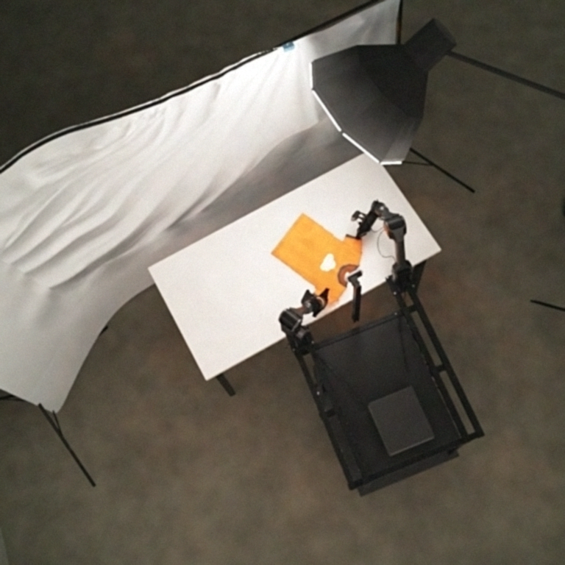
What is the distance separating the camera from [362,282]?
147.61 inches

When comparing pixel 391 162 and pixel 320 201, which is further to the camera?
pixel 320 201

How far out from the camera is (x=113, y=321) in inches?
179.95

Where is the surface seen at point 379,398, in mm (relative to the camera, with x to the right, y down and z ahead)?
(481, 572, 3548)

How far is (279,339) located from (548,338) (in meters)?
1.737

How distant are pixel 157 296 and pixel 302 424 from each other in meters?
1.237

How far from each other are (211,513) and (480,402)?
169.2 centimetres

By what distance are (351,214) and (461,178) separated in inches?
47.47

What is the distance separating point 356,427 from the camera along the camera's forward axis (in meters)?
3.509

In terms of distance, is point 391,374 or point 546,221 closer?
point 391,374

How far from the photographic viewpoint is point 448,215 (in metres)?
4.642

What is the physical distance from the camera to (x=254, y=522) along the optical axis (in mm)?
4088

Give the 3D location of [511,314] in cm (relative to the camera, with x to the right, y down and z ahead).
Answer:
(139.9, 19.5, 438.7)

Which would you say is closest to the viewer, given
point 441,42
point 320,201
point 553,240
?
point 441,42

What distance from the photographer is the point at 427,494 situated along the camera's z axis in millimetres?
4069

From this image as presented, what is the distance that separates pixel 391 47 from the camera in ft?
9.441

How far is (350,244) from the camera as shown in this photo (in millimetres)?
3816

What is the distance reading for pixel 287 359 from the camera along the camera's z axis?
4399mm

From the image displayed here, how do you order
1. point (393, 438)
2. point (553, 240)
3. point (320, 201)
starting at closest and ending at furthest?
point (393, 438), point (320, 201), point (553, 240)

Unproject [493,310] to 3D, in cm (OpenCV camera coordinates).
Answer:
(129.2, 16.9, 440.5)

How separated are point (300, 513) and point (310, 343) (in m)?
1.104

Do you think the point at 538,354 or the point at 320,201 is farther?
the point at 538,354

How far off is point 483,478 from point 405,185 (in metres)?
1.904
